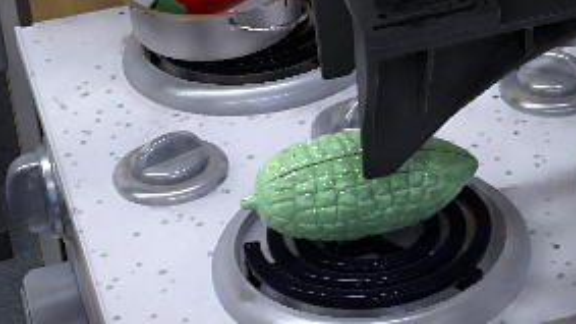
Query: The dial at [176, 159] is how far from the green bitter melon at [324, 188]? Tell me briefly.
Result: Best guess: 123 mm.
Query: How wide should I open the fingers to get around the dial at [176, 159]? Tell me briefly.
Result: About 22 mm across.
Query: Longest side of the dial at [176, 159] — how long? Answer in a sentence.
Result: I'd put the dial at [176, 159] at 35 mm.
